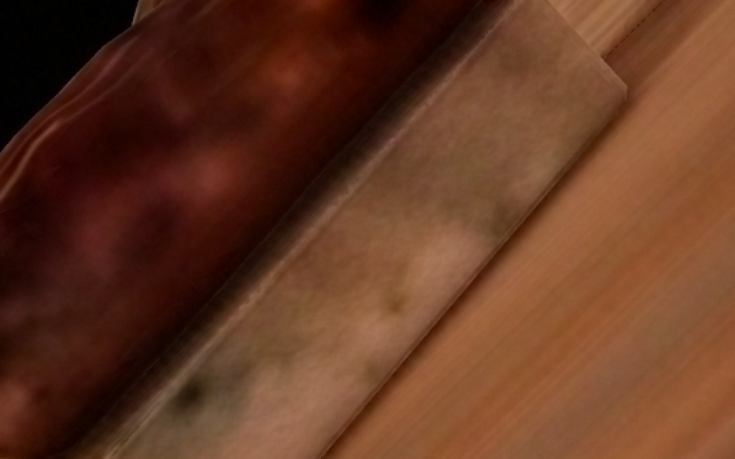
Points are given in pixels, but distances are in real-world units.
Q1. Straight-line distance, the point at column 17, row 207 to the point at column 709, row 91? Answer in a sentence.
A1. A string stretched from the point at column 17, row 207 to the point at column 709, row 91 would measure 99 mm.

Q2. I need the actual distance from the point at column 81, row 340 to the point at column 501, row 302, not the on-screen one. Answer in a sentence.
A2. The point at column 81, row 340 and the point at column 501, row 302 sit about 59 mm from each other.

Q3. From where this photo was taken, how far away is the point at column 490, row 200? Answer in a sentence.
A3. From the viewpoint of this photo, the point at column 490, row 200 is 297 mm away.

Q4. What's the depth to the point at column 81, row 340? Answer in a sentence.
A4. Relative to the camera, the point at column 81, row 340 sits at a depth of 282 mm.

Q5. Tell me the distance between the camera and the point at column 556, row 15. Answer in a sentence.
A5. From the viewpoint of this photo, the point at column 556, row 15 is 303 mm away.

